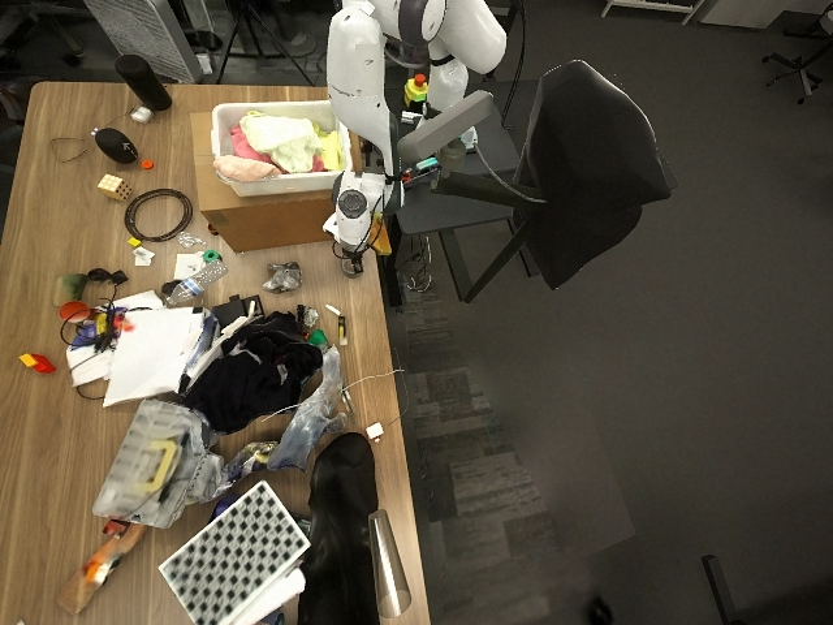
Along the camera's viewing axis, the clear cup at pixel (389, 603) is 83.7cm out.
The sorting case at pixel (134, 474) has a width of 21.6cm.
